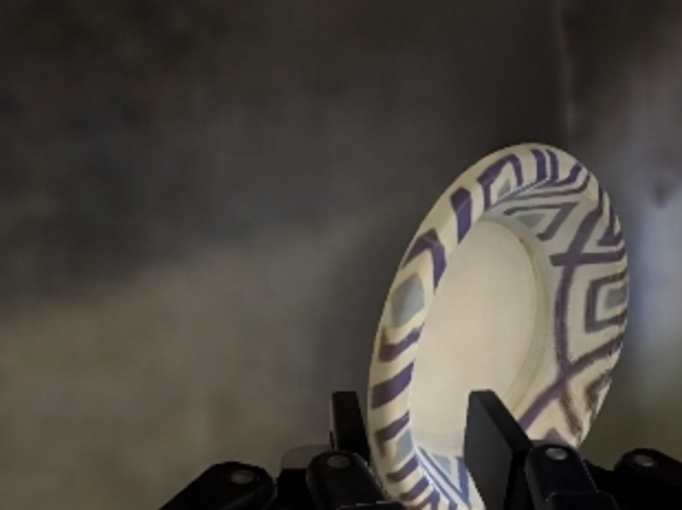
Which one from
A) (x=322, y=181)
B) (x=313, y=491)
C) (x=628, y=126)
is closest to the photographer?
(x=313, y=491)

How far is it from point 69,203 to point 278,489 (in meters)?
0.097

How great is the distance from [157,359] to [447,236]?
0.316 ft

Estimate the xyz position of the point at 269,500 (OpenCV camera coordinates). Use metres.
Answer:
(-0.013, 0.044, 0.108)

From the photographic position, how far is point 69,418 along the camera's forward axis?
169 millimetres

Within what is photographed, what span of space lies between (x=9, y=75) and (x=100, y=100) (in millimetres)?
26

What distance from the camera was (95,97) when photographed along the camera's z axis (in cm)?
16.1

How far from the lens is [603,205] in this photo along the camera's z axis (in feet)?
0.808

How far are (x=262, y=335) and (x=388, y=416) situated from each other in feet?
0.158

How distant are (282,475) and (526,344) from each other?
19.3 centimetres

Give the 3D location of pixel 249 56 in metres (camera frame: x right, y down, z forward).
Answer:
(-0.027, -0.061, 0.186)

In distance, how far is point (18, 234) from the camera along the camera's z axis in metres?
0.154

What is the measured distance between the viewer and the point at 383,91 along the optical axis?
0.218 meters

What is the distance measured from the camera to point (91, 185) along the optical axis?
0.164 metres

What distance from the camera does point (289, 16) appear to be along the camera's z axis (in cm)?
19.2

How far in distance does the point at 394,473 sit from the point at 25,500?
0.119 metres

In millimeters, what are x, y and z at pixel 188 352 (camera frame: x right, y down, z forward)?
(-47, 30, 189)

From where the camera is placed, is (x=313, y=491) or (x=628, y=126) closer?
(x=313, y=491)

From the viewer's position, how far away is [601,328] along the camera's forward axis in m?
0.274

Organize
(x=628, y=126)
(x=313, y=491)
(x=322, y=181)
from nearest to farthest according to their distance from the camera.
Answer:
1. (x=313, y=491)
2. (x=322, y=181)
3. (x=628, y=126)

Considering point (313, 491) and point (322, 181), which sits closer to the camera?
point (313, 491)

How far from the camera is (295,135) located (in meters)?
0.200
